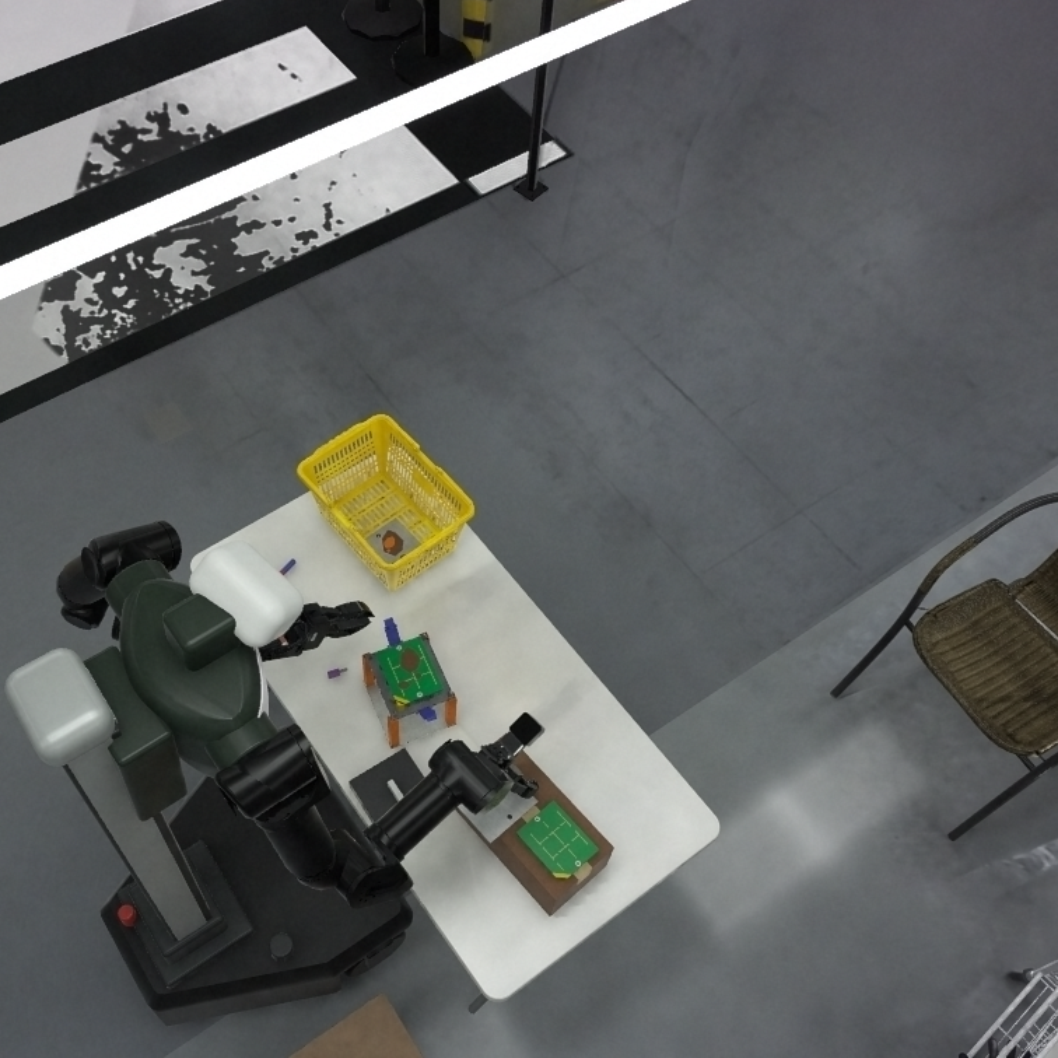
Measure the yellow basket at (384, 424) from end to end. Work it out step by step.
Physical size ≈ 36.5 cm
Endpoints: (334, 439), (441, 558)
Apparent size = √((441 - 334)² + (558 - 439)²) = 160 px
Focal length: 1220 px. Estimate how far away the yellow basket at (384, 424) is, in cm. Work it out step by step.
Distance = focal length × physical size / apparent size = 1220 × 36.5 / 160 = 278.3 cm
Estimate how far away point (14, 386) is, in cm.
393.6
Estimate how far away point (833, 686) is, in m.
3.406
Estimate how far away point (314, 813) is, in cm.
185.4
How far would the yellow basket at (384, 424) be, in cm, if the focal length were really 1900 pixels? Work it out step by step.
Distance = focal length × physical size / apparent size = 1900 × 36.5 / 160 = 433.4 cm
